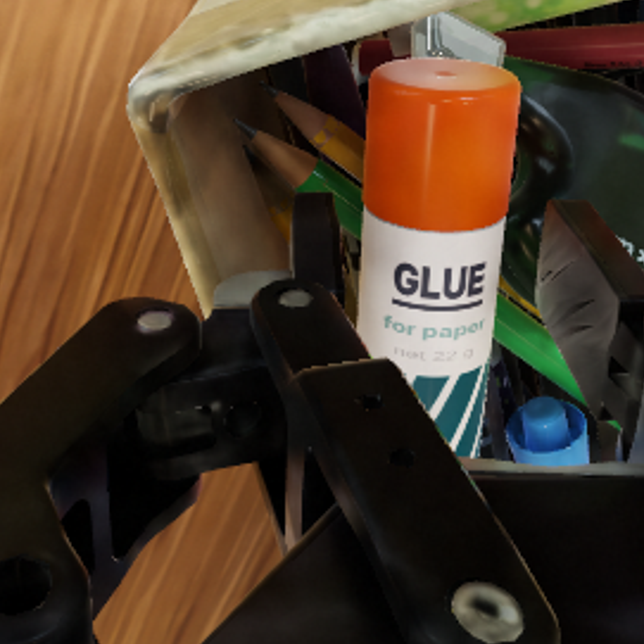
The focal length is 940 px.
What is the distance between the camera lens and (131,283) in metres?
0.286

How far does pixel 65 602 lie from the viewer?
0.080 meters

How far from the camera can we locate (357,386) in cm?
10.2

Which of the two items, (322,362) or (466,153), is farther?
(466,153)

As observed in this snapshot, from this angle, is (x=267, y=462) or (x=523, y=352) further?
(x=523, y=352)

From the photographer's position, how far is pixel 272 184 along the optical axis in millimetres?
201

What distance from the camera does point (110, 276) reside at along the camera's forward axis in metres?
0.285

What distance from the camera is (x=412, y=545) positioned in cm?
8.2

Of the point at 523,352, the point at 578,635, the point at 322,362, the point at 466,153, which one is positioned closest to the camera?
the point at 578,635

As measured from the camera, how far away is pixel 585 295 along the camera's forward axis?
149mm

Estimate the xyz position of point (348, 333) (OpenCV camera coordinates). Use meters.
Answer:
(0.003, 0.001, 0.118)

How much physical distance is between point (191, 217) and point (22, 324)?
160mm

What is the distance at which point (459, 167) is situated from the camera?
0.159 metres

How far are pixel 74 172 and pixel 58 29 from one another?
42 mm

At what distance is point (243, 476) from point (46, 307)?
8.8 cm

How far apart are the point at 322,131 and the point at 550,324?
0.056 meters

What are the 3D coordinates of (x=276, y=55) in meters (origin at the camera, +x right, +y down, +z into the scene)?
(-0.007, -0.041, 0.139)
